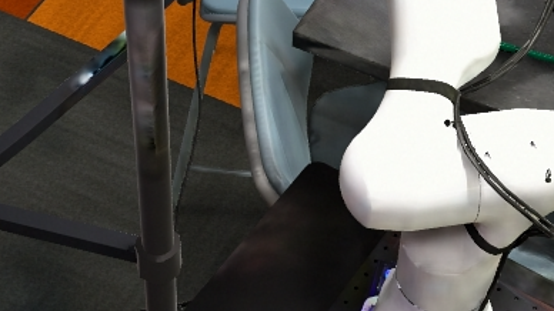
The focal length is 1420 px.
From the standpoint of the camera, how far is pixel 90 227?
1.48 m

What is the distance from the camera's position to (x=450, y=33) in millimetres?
1397

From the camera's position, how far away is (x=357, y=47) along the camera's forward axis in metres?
2.11

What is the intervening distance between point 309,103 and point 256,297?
1.55m

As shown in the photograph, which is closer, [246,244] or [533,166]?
[533,166]

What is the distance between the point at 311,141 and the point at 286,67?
21.1cm

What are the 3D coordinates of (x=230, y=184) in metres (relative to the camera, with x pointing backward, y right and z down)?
(-3.176, -0.103, 0.065)

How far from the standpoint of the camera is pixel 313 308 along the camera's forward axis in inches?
70.85

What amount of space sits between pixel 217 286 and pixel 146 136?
536 mm

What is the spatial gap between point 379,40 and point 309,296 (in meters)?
0.48

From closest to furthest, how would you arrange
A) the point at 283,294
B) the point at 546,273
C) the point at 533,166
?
the point at 533,166 < the point at 283,294 < the point at 546,273

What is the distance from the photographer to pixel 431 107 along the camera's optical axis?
139.0 centimetres

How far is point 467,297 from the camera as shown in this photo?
5.047ft

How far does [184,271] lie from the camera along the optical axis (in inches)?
119.29

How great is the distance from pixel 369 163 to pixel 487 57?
16.3 centimetres

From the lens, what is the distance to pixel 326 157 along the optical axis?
8.030ft

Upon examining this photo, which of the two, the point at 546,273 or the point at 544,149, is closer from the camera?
the point at 544,149

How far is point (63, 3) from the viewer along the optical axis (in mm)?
3521

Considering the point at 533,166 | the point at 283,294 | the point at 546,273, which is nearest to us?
the point at 533,166

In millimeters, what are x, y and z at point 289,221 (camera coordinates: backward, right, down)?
(-1884, 16, 88)

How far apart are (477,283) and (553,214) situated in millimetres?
896

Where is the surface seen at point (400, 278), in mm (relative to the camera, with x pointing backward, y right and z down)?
(-1575, 137, 137)
